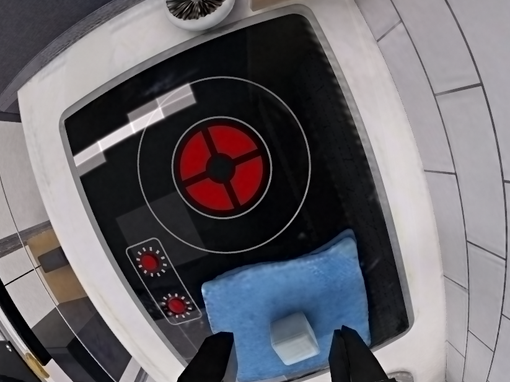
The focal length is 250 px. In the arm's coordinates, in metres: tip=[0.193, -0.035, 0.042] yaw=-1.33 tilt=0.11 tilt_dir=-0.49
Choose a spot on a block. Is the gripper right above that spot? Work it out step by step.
Block: pixel (287, 335)
Going straight down, the gripper lands at: (274, 293)
Error right in the image: about 0.007 m
Error up in the image: about -0.019 m
Image right, in the arm's axes = (cos(yaw), sin(yaw)) = (cos(-1.33), sin(-1.33)) = (0.238, -0.971)
Image up, in the arm's axes = (-sin(yaw), cos(yaw)) = (0.971, 0.238)
Move = error right * image right + error up * image up = 0.007 * (0.238, -0.971) + (-0.019) * (0.971, 0.238) = (-0.017, -0.011) m
New position = tip + move = (0.193, -0.035) + (-0.017, -0.011) = (0.176, -0.046) m
Distance to move = sqrt((-0.017)^2 + (-0.011)^2) = 0.02025 m
Lined up (within 0.02 m)? 0.02025 >= 0.02, so no
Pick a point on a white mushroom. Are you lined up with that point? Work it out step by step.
White mushroom: pixel (206, 3)
Going straight down, the gripper lands at: (274, 293)
Error right in the image: about -0.041 m
Error up in the image: about 0.178 m
Image right, in the arm's axes = (cos(yaw), sin(yaw)) = (cos(-1.33), sin(-1.33)) = (0.238, -0.971)
Image up, in the arm's axes = (-sin(yaw), cos(yaw)) = (0.971, 0.238)
Move = error right * image right + error up * image up = -0.041 * (0.238, -0.971) + 0.178 * (0.971, 0.238) = (0.163, 0.082) m
New position = tip + move = (0.193, -0.035) + (0.163, 0.082) = (0.356, 0.047) m
Distance to move = sqrt(0.163^2 + 0.082^2) = 0.182 m
Lined up (within 0.02 m)? 0.182 >= 0.02, so no
